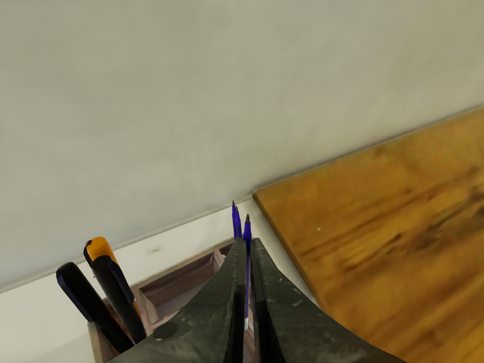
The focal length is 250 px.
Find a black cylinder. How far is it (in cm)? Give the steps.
Position in the image: (92, 312)
Edges: (60, 265), (104, 323)
Size in pixels = sqrt((104 - 60)^2 + (323 - 265)^2) = 73 px
Real size: about 5.1 cm
Depth = focal length * real size / size in pixels = 250 * 5.1 / 73 = 17.5 cm
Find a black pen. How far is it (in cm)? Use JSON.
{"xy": [110, 332], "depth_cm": 17.9}
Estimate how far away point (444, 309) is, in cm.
27.7
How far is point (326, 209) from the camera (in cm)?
33.3
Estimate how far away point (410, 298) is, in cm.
27.9
